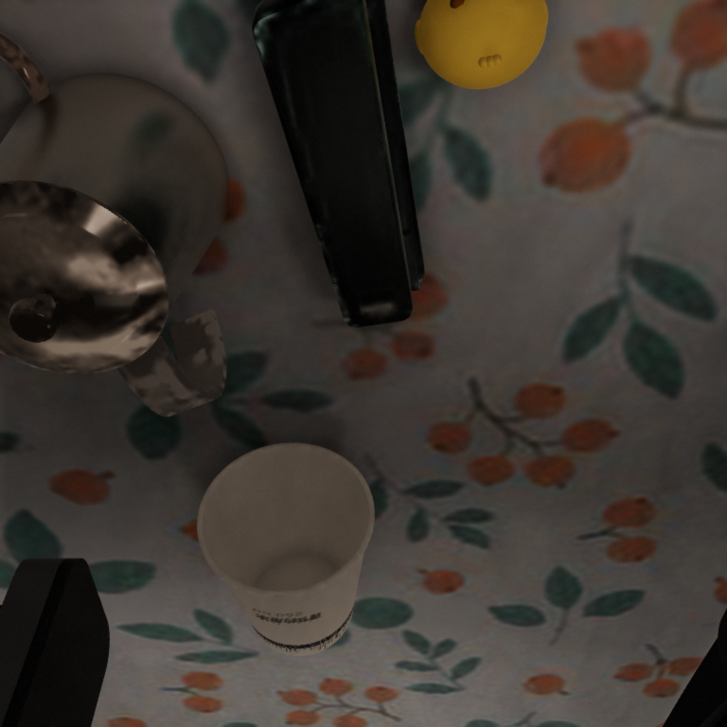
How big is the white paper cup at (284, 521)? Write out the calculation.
True size ≈ 9.2 cm
Edges: (257, 634), (304, 443)
Size in the image = √((304 - 257)² + (634 - 443)²) = 197 px
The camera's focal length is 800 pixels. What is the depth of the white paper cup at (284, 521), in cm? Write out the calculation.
Depth = focal length × true size / size in the image = 800 × 9.2 / 197 = 37.4 cm
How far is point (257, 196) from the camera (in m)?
0.288
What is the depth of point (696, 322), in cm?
32.2
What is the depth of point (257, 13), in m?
0.211
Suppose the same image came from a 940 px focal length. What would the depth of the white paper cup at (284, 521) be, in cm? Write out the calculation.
Depth = focal length × true size / size in the image = 940 × 9.2 / 197 = 43.9 cm
